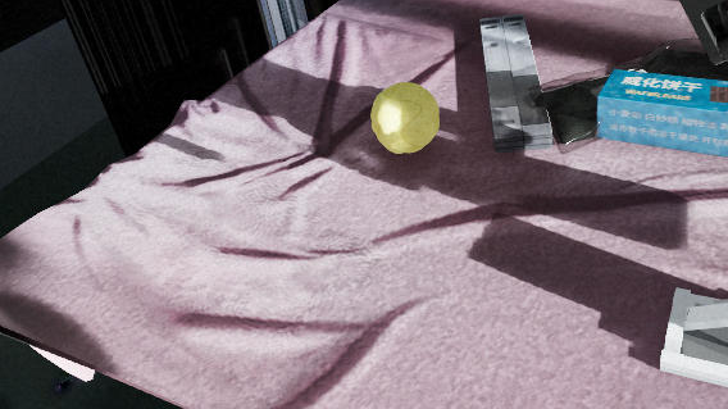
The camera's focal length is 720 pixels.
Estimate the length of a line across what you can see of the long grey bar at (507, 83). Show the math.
Real size ≈ 5.6 cm
Edge pixels: (487, 86), (539, 80)
Apparent size = √((539 - 487)² + (86 - 80)²) = 52 px
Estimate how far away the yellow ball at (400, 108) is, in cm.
67.9
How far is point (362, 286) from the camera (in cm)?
57.0
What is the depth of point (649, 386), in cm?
45.6
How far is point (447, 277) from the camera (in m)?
0.567
